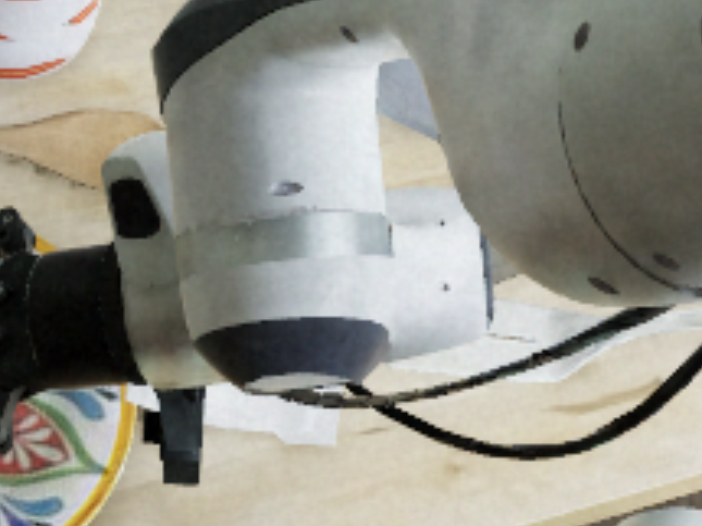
Question: Depth of the wooden spoon @ (53, 142) from the viewer?
Answer: approx. 112.2 cm

Question: Find the depth of the spot at (419, 181).
Answer: approx. 119.9 cm

Question: Estimate the distance between the camera and the spot at (514, 285).
Answer: approx. 117.6 cm

Question: need distance the wooden spoon @ (53, 142) to the spot at (364, 21)
Answer: approx. 52.5 cm

Question: how much further is the spot at (184, 380) than the spot at (364, 21) from the cam
Answer: approx. 19.2 cm

Question: Depth reading at the spot at (657, 331)?
Answer: approx. 113.9 cm

Question: From where this photo was taken, how far away is the spot at (86, 295)?
Answer: approx. 82.6 cm

